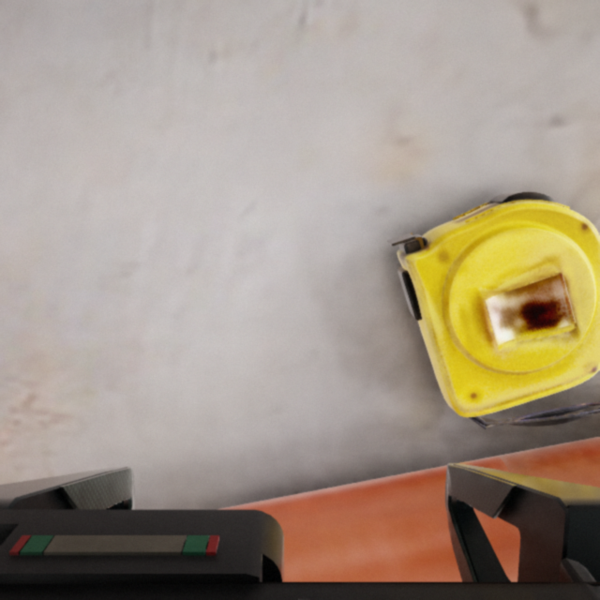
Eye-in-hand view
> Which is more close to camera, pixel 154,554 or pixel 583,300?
Pixel 154,554, by the look of it.
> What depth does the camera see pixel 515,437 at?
0.292 m.
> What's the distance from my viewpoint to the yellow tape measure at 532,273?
That's 0.238 m.
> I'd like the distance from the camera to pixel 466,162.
0.272 m or so.
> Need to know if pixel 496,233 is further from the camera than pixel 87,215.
no
